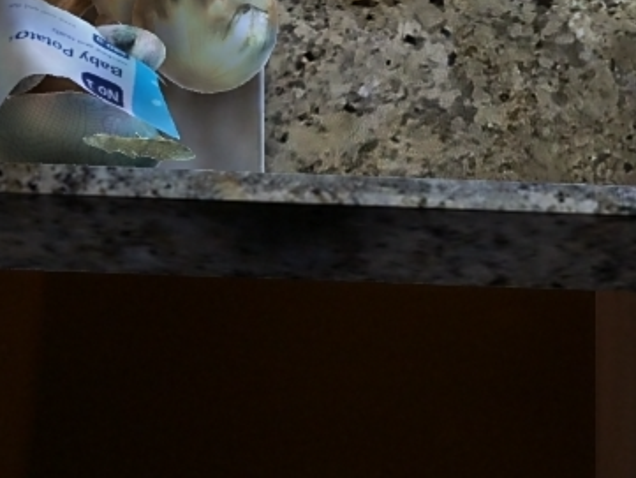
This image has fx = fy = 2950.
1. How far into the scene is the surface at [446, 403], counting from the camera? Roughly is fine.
2.7 metres
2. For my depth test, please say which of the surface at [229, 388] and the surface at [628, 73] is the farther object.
The surface at [229, 388]
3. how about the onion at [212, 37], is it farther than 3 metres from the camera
No
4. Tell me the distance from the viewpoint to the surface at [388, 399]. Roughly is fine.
2.7 metres
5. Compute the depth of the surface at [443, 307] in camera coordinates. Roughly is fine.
2.8 metres
